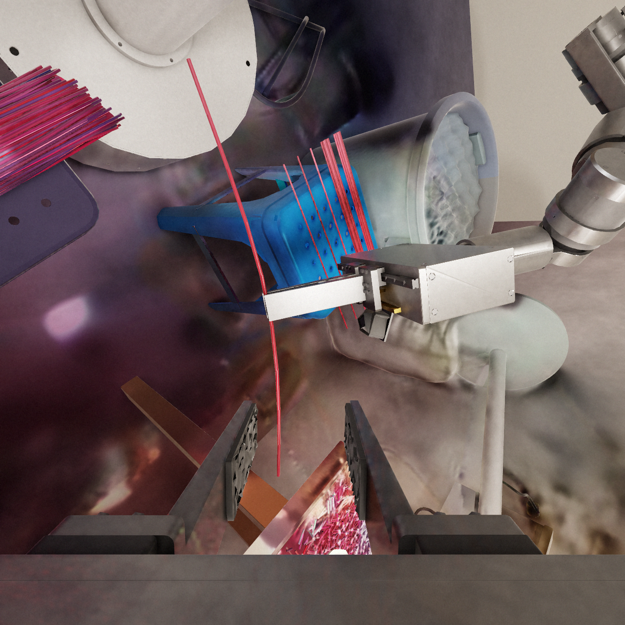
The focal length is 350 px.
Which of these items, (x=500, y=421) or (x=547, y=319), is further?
(x=547, y=319)

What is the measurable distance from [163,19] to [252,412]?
0.655m

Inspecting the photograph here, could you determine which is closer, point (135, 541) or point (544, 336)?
point (135, 541)

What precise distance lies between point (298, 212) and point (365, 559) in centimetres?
69.7

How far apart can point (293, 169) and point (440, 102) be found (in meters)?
0.410

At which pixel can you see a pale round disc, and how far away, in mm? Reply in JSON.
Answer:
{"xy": [518, 336], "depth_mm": 1093}

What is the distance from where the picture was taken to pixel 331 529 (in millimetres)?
467

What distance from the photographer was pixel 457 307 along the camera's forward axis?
0.872 ft

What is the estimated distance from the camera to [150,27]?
1.848 feet

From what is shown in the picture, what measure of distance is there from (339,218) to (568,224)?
51.4 centimetres

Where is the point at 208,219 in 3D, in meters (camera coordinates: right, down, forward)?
(-0.240, -0.215, 0.817)

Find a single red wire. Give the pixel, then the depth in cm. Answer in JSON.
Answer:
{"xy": [263, 281], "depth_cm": 30.4}

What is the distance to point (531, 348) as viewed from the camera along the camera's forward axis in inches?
43.18

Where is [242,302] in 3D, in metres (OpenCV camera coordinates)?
(-0.191, -0.026, 0.967)

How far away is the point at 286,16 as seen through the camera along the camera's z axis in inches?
44.49

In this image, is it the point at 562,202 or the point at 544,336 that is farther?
the point at 544,336

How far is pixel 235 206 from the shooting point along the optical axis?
0.780 metres

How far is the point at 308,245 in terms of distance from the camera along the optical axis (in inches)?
29.46

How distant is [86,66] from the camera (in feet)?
1.939
